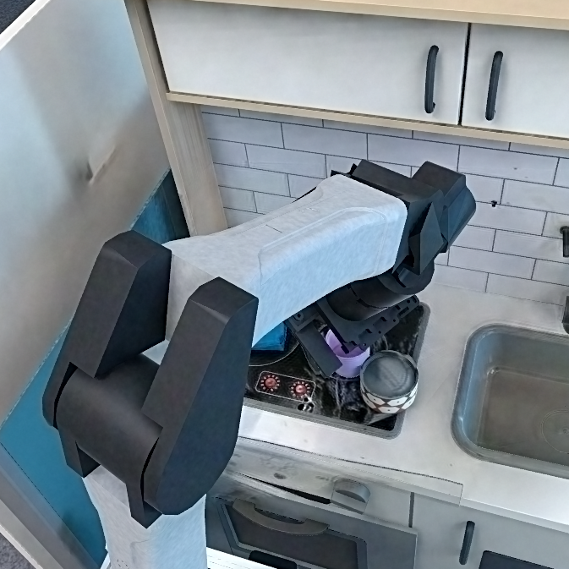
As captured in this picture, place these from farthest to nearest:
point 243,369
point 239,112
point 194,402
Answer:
point 239,112 → point 243,369 → point 194,402

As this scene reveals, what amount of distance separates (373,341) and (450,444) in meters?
0.174

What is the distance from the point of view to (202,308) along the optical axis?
353mm

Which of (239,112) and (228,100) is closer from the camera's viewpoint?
(228,100)

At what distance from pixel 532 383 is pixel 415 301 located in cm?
25.6

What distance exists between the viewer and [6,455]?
68.3 centimetres

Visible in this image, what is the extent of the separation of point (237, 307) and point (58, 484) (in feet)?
1.727

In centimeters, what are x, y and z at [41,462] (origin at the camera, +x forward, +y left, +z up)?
(74.4, 24.7, -18.1)

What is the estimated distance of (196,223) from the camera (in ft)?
2.880

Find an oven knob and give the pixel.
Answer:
(351,492)

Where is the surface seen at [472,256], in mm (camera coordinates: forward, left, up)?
(867, -223, 33)

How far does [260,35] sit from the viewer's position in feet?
2.162

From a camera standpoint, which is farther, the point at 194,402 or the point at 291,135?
the point at 291,135

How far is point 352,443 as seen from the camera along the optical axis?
78.8 centimetres

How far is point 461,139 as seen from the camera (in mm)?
747

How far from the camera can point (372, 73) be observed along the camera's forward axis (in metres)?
0.650

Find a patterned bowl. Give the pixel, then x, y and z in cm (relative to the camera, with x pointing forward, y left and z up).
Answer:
(379, 402), at (78.9, -10.2, -12.8)

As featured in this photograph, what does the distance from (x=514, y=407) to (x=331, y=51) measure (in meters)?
0.475

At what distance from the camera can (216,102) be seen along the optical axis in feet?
2.411
